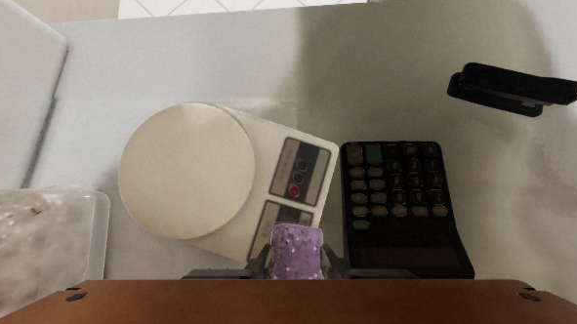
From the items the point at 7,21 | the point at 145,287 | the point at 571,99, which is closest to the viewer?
the point at 145,287

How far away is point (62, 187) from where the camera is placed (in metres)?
0.21

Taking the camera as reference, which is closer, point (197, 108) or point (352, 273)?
point (352, 273)

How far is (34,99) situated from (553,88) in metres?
0.60

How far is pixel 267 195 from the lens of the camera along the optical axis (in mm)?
201

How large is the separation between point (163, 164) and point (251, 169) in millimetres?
93

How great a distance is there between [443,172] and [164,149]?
30.8cm

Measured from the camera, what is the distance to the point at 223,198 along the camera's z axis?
192 mm

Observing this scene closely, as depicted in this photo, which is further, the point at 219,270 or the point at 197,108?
the point at 197,108

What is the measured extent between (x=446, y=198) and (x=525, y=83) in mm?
152

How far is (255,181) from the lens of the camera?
0.20 meters

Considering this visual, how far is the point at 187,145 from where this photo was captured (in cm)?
20.0

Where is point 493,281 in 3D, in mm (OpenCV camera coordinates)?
(71, 41, 64)

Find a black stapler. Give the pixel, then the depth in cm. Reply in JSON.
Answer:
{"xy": [548, 92], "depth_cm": 19.1}

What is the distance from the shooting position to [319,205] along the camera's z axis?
0.667ft

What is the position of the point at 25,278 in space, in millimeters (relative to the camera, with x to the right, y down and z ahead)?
(-237, 105, 176)

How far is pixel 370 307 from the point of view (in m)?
0.05

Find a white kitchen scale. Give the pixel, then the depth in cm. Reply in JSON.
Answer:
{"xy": [216, 207], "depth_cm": 19.1}

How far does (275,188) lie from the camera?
0.20m
